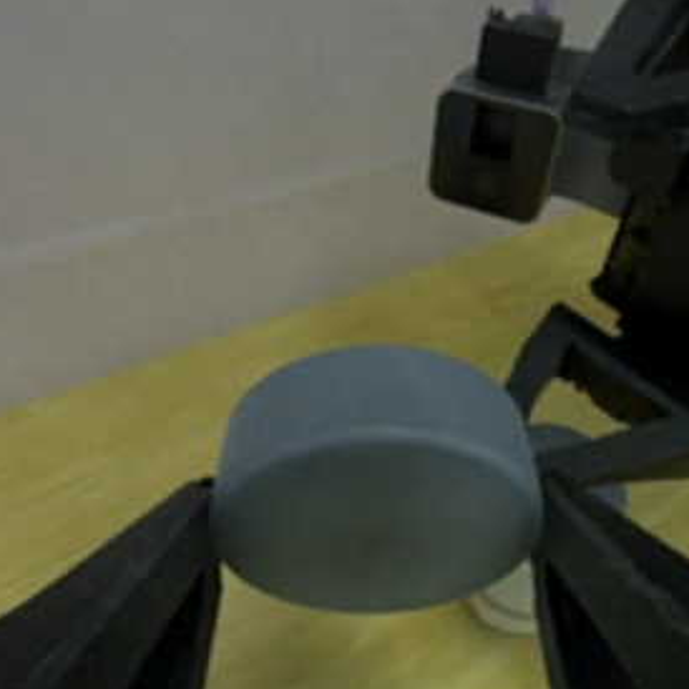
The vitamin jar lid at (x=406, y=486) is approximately 4.4 cm in width.
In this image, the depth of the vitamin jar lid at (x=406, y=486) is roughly 7.9 cm.
